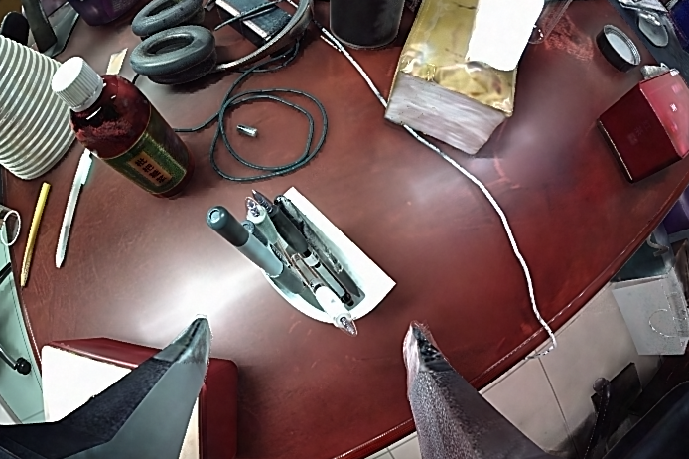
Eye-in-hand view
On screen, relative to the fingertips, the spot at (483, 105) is higher.
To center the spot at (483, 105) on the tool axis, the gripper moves 12.8 cm to the right and 5.1 cm up.
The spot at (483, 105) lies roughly 23.3 cm from the fingertips.
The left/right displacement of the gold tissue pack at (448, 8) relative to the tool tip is 11.2 cm to the right.
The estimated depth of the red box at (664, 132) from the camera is 23.0 cm.
